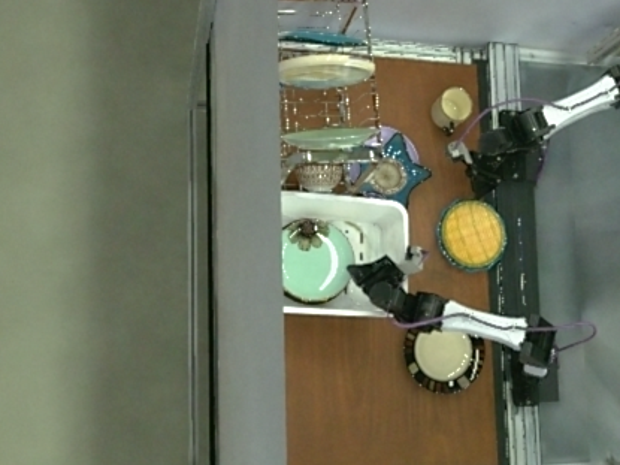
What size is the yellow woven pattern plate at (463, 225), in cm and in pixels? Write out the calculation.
Real size ≈ 17.5 cm
Edges: (449, 210), (495, 257)
Apparent size = √((495 − 449)² + (257 − 210)²) = 66 px
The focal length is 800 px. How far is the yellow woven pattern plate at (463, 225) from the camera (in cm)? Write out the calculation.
Distance from the camera = focal length × real size ÷ apparent size = 800 × 17.5 ÷ 66 = 212.1 cm
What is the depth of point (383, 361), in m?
2.047
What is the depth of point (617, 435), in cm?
220.8
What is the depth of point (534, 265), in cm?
219.9
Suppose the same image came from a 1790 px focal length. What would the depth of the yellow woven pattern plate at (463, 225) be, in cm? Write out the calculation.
Distance from the camera = focal length × real size ÷ apparent size = 1790 × 17.5 ÷ 66 = 474.6 cm
